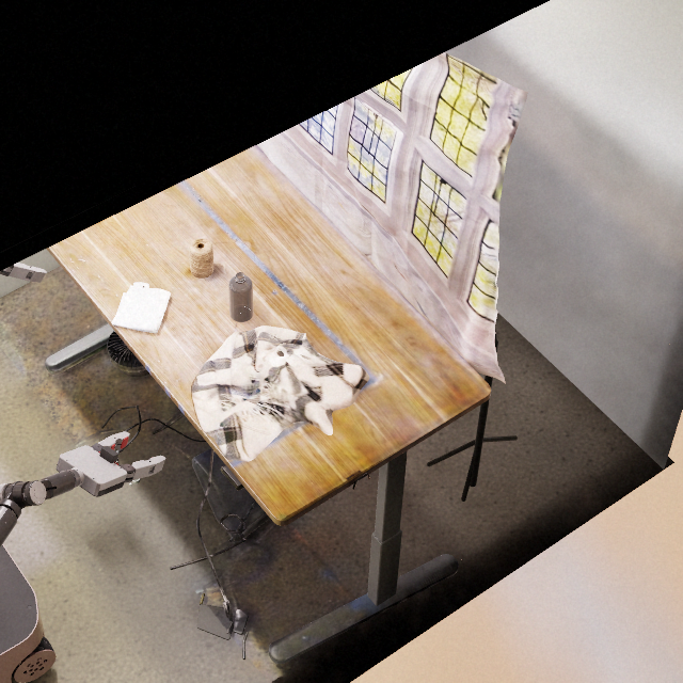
(1) What's the distance to the dark grey bottle at pixel 242,301 from the camera position?
Solution: 4.59 m.
(2) What is the true 3D distance from the beige checked scarf at pixel 253,380 to the white folded cloth at pixel 147,312?
Solution: 0.39 m.
(3) Quick sanity check: the spot at pixel 17,27 more than 5 m out from the camera?
Solution: No.
(4) Say how far the dark grey bottle at pixel 242,301 is from the brown twine spool at pixel 204,253.
Solution: 0.21 m.
(5) Where along the depth axis is the brown twine spool at pixel 204,253, counting from the camera?
Solution: 4.69 m.
(6) For the log: distance between the spot at pixel 280,331 and the spot at pixel 17,27?
Solution: 1.73 m.
